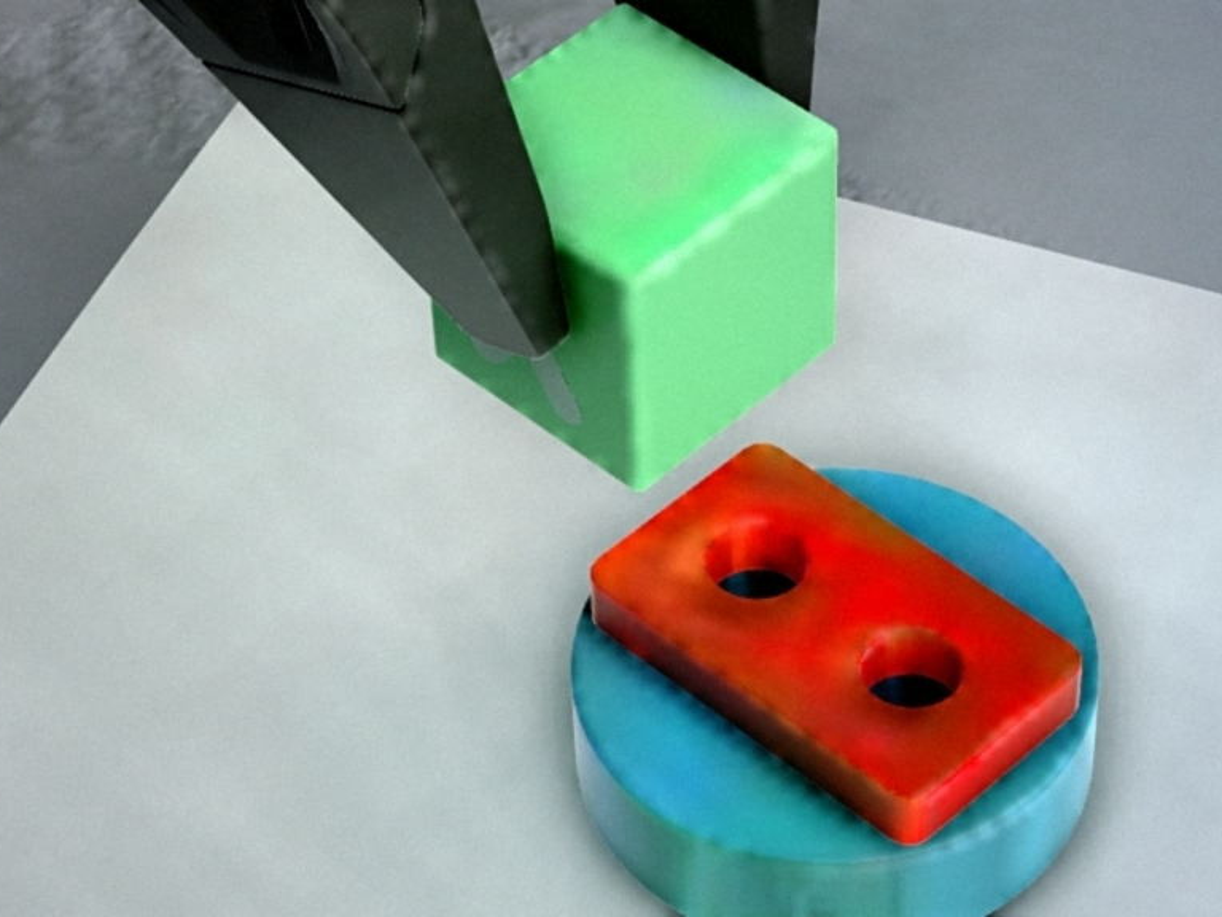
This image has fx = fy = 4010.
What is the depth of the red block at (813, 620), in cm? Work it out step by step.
Actual span ≈ 4.4 cm
Opposite edges: (661, 511), (1014, 765)
Apparent span = √((1014 - 661)² + (765 - 511)²) = 435 px
Distance = focal length · actual span / apparent span = 4010 · 4.4 / 435 = 40.6 cm
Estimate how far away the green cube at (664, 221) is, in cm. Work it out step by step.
Actual span ≈ 3.7 cm
Opposite edges: (541, 427), (750, 78)
Apparent span = √((750 - 541)² + (427 - 78)²) = 407 px
Distance = focal length · actual span / apparent span = 4010 · 3.7 / 407 = 36.5 cm
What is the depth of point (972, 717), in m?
0.377
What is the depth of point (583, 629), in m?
0.395
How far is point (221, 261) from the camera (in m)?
0.451
